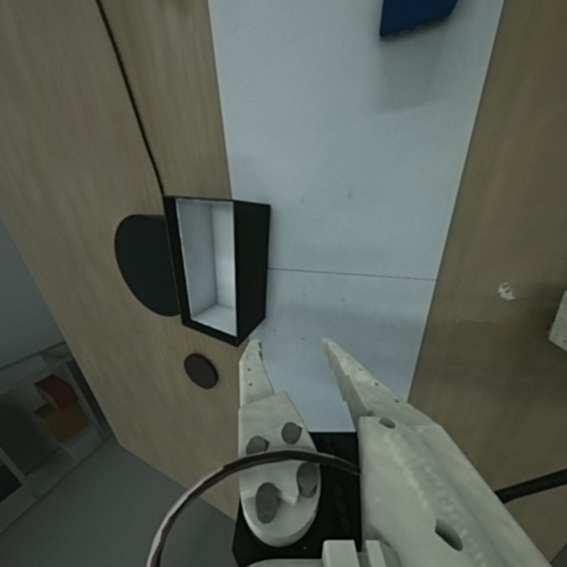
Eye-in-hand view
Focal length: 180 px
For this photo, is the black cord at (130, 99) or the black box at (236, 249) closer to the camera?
The black box

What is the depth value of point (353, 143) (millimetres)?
147 mm

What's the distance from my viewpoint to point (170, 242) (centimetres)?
17.9 cm

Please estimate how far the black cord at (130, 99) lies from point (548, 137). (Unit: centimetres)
39.2 cm

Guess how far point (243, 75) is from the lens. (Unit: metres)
0.158 m

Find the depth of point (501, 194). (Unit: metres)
0.128 m

